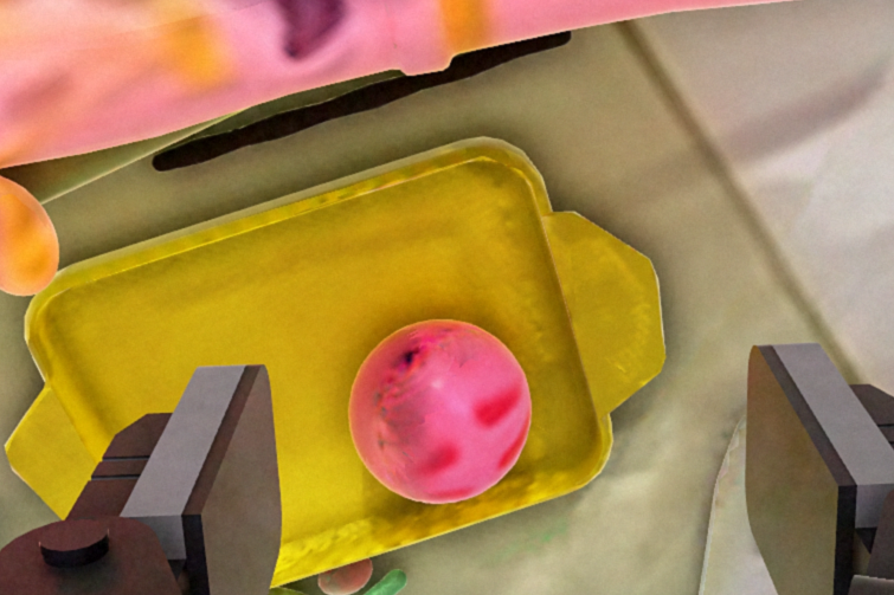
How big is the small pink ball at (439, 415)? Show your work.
Actual size ≈ 3.4 cm
Endpoints: (439, 319), (439, 503)
Size in the image = 503 − 319 = 184 px
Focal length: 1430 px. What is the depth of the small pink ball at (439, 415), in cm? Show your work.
Distance from the camera = focal length × actual size / size in the image = 1430 × 3.4 / 184 = 26.4 cm
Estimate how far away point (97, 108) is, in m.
0.199
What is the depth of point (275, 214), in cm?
26.1
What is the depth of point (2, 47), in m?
0.194
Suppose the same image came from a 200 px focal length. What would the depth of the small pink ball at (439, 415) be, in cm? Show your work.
Distance from the camera = focal length × actual size / size in the image = 200 × 3.4 / 184 = 3.7 cm
